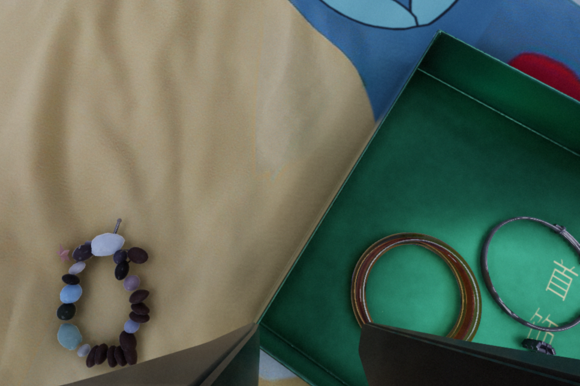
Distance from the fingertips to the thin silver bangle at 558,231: 197 millimeters.
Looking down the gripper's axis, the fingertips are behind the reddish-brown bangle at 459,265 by 74 millimeters.
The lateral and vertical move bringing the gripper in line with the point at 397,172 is 74 millimeters to the right and 14 millimeters up.
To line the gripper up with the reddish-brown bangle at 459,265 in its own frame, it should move 99 millimeters to the right and 30 millimeters down.
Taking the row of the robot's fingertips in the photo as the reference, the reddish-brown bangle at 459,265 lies above it.
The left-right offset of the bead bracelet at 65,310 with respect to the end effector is 132 millimeters to the left.
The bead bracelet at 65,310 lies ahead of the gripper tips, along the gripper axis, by 63 millimeters.
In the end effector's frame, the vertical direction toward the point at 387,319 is down.
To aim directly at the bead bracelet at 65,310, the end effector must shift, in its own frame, down.
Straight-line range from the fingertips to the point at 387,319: 109 millimeters.
